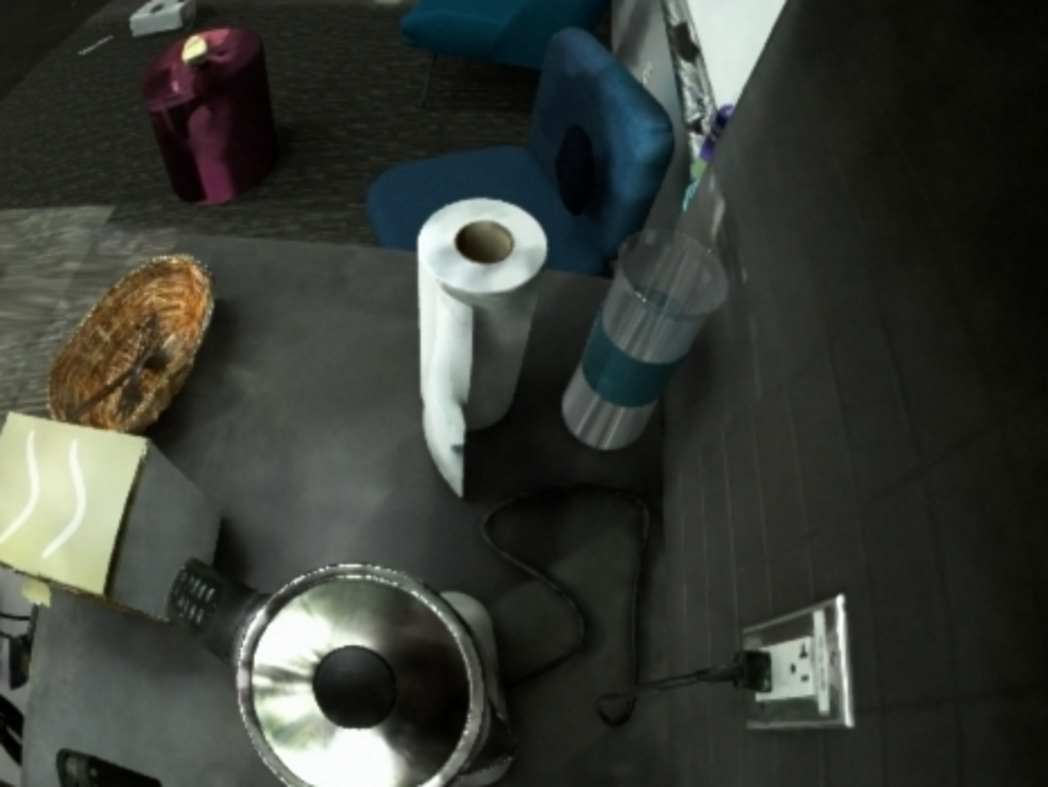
Question: Estimate depth: the power plug. [centimeters] Format: JSON
Answer: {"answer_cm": 30.3}

Question: Estimate depth: the clear container. [centimeters] Format: JSON
Answer: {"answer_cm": 40.2}

Question: Estimate depth: the paper towel roll. [centimeters] Format: JSON
Answer: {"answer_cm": 44.4}

Question: Estimate depth: the box at pixel [77, 525]. [centimeters] Format: JSON
Answer: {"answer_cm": 27.3}

Question: Estimate depth: the black cable. [centimeters] Format: JSON
Answer: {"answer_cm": 47.4}

